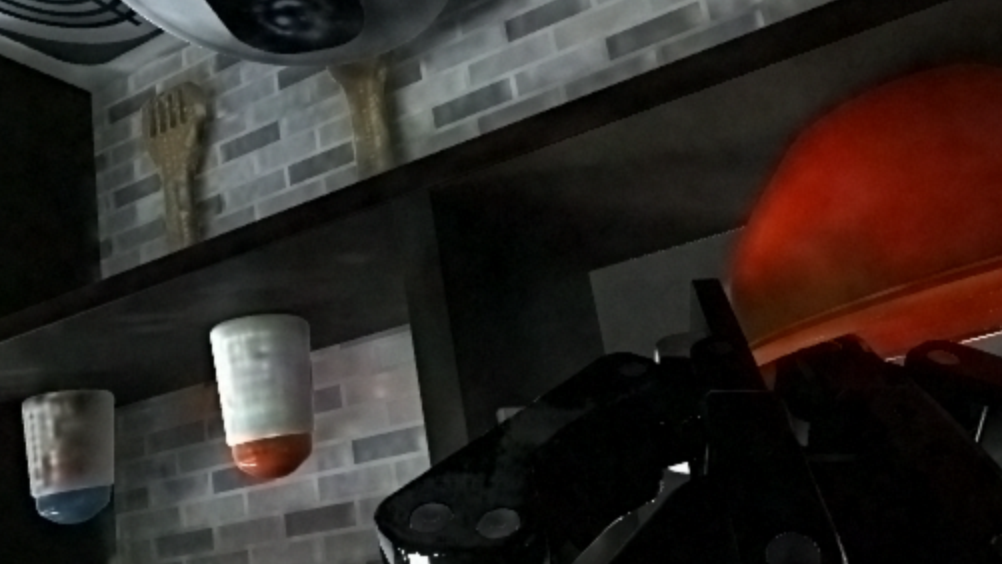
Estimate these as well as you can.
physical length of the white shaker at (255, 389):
2.4 in
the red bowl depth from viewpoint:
4.6 in
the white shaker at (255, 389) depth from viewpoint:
9.2 in
